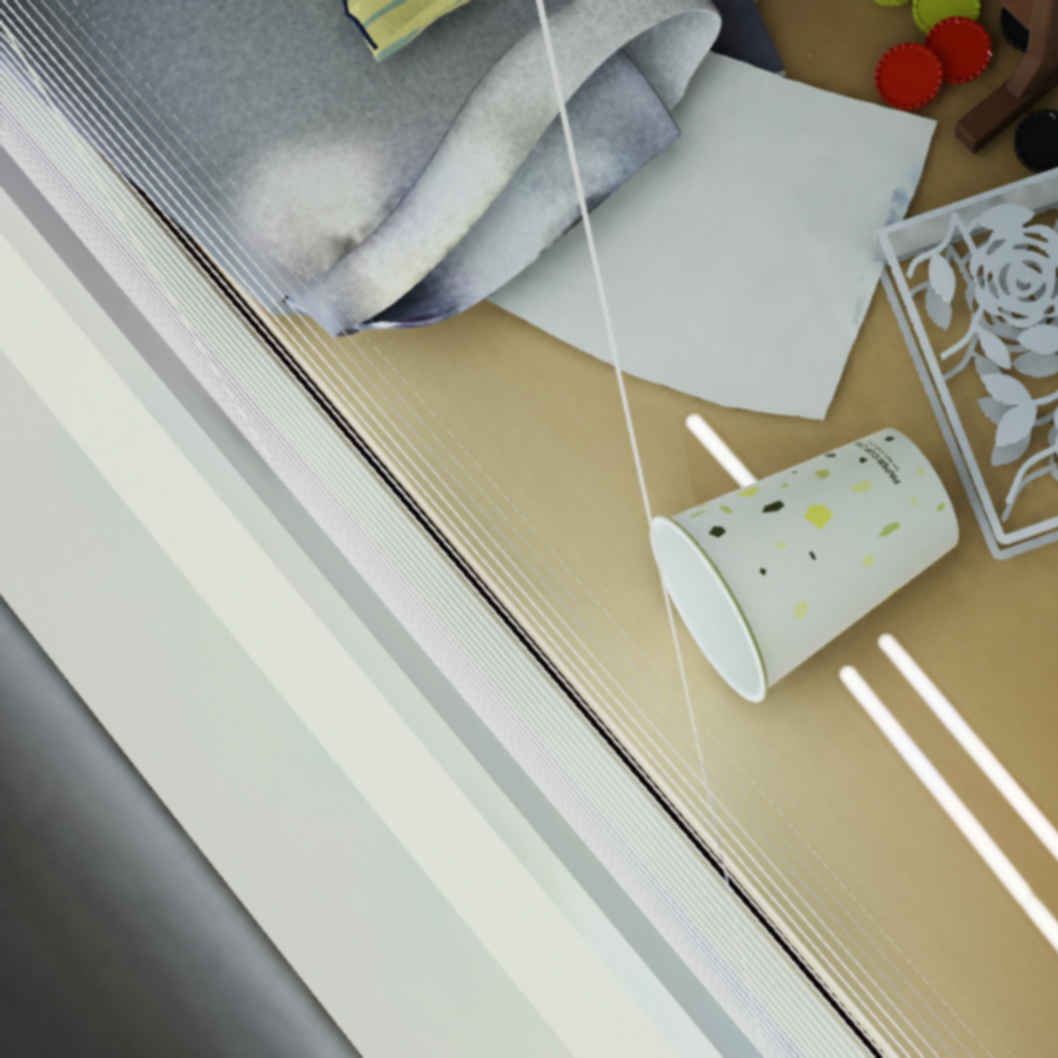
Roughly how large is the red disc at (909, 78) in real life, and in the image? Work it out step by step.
Physical size ≈ 3.3 cm
Endpoints: (909, 43), (909, 111)
Apparent size = 111 - 43 = 68 px
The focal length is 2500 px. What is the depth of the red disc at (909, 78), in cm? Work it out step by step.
Distance from the camera = focal length * physical size / apparent size = 2500 * 3.3 / 68 = 121.3 cm
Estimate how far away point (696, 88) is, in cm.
116.6
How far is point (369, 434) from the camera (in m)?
1.13
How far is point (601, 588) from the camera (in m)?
1.10
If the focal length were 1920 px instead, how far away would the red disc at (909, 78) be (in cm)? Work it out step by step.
Distance from the camera = focal length * physical size / apparent size = 1920 * 3.3 / 68 = 93.2 cm
